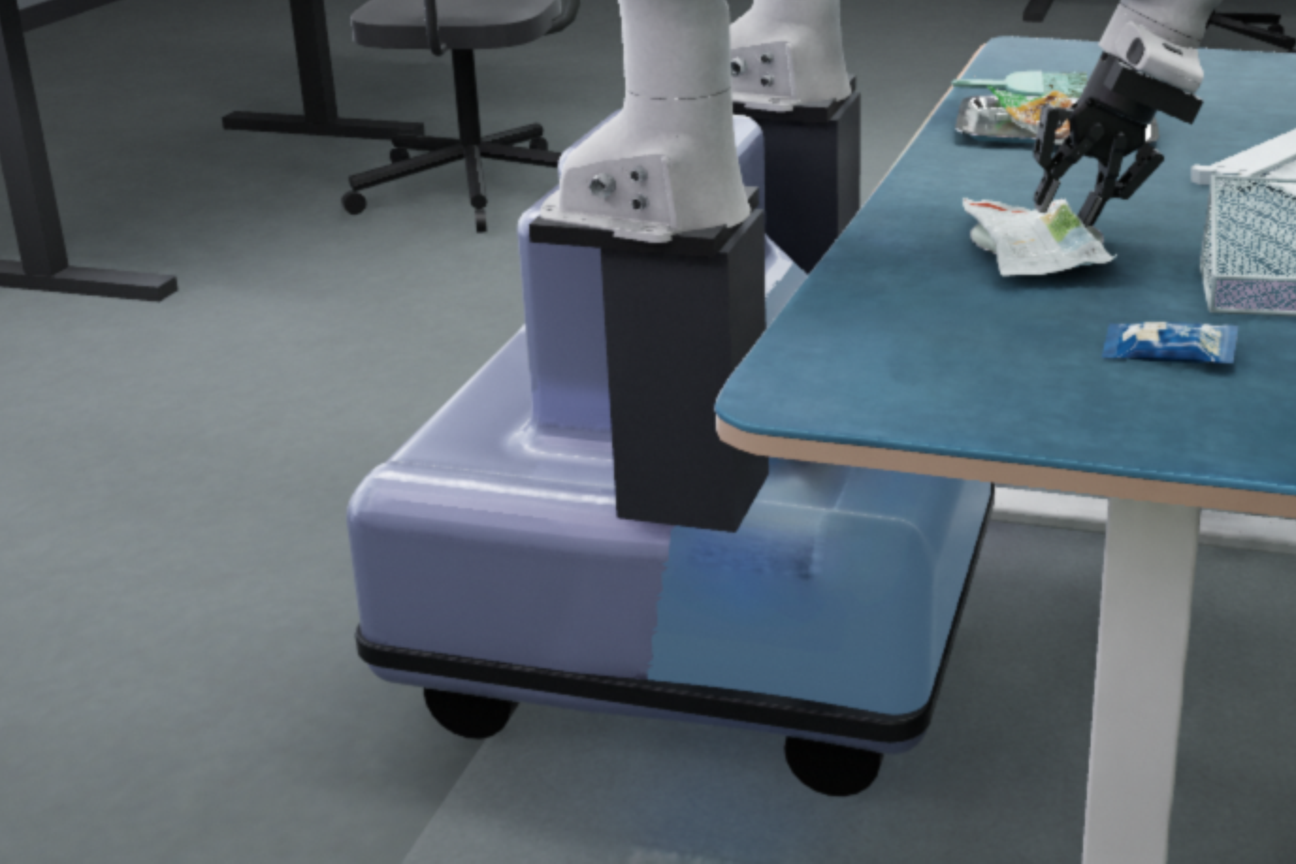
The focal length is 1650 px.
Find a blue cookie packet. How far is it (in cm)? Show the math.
Pixel: (1157, 345)
Edge pixels: (1106, 338), (1235, 346)
Apparent span = sqrt((1235 - 1106)^2 + (346 - 338)^2) = 129 px
Physical span: about 11.1 cm
Distance = focal length * physical span / apparent span = 1650 * 11.1 / 129 = 142.0 cm
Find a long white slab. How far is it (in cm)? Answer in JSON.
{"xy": [1251, 166], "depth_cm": 188.9}
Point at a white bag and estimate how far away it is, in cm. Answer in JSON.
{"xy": [1070, 241], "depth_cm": 165.3}
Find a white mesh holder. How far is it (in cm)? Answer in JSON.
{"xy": [1212, 211], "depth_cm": 157.4}
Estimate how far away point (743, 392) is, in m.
1.39
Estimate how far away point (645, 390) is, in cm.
179.0
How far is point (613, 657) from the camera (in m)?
1.95
